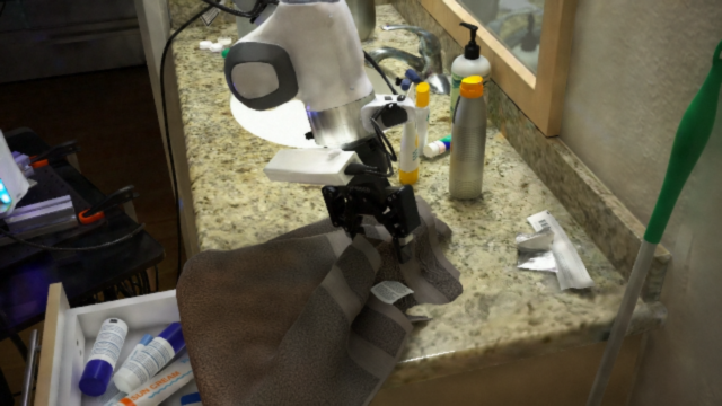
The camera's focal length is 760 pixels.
need width of the spray can seen at (468, 142)
No need to be exact.
Answer: For the spray can seen at (468, 142), the width is 0.05 metres.
How far away does the spray can seen at (468, 142) sit from the point where this was shot? No need to be exact.
Answer: The spray can seen at (468, 142) appears at a camera distance of 1.12 metres.
Work out how long the spray can seen at (468, 142) is. No need to be exact.
Answer: The object referred to as the spray can seen at (468, 142) is roughly 0.19 metres long.
Camera-to-long white packet seen at (562, 248) range? No need to be exact.
Answer: By my estimate, the long white packet seen at (562, 248) is 1.06 metres from the camera.
